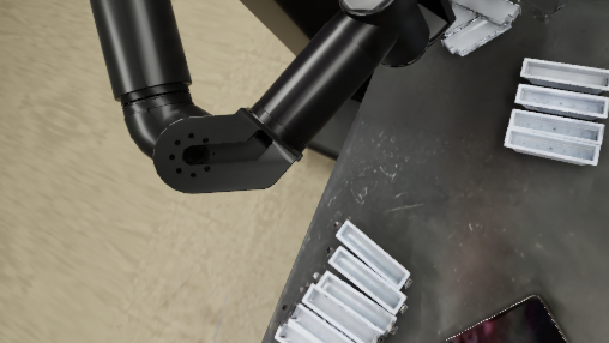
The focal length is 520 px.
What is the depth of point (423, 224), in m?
0.879
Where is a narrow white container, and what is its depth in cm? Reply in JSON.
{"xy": [389, 274], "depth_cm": 84.6}
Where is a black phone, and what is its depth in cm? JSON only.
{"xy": [530, 337], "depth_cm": 76.3}
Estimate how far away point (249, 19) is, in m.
2.378
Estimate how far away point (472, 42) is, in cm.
93.1
